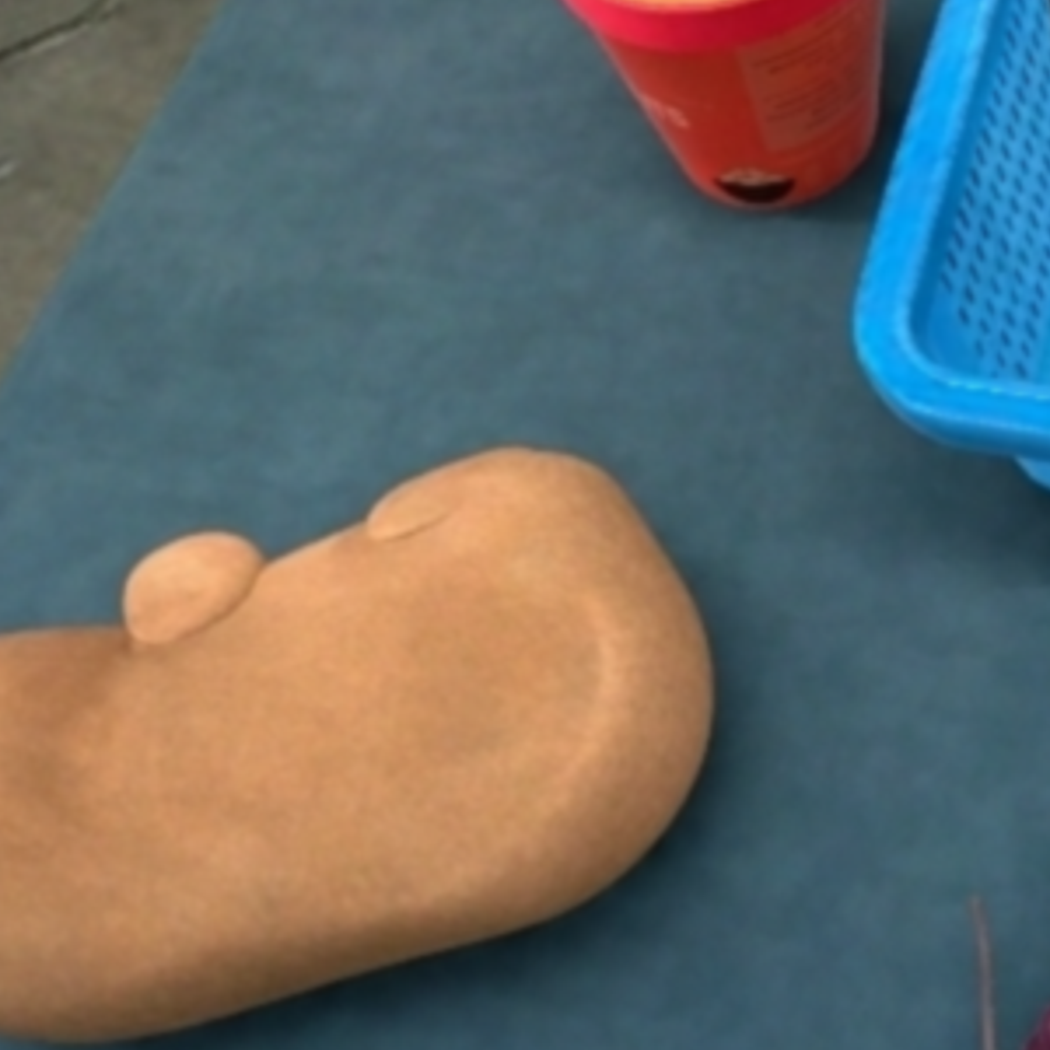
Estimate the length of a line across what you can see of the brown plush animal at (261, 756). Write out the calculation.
Actual size ~ 13.4 cm
Edges: (196, 536), (329, 983)
Apparent size = sqrt((329 - 196)**2 + (983 - 536)**2) = 466 px
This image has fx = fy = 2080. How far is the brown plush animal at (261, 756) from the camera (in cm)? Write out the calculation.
Depth = focal length * actual size / apparent size = 2080 * 13.4 / 466 = 59.8 cm
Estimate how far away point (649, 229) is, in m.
0.74
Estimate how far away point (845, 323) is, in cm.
70.0
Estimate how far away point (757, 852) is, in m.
0.60
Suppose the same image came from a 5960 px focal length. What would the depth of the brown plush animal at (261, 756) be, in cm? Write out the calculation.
Depth = focal length * actual size / apparent size = 5960 * 13.4 / 466 = 171.4 cm
